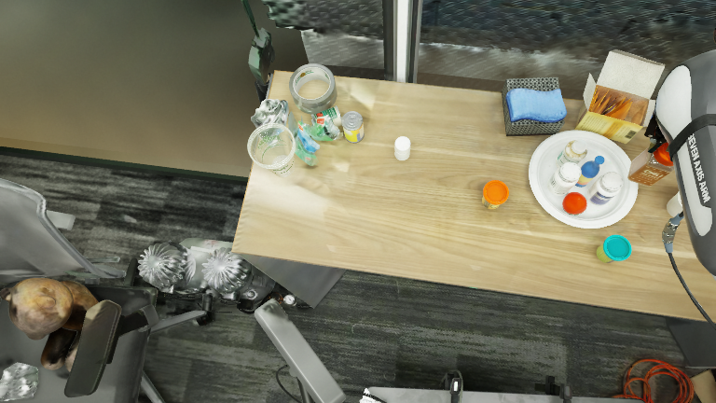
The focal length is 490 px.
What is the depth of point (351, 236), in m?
1.029
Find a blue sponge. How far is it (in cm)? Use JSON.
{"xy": [556, 112], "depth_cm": 99.9}
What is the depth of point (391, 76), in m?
1.161
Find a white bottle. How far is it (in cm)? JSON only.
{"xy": [592, 192], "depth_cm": 98.4}
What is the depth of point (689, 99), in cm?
49.8
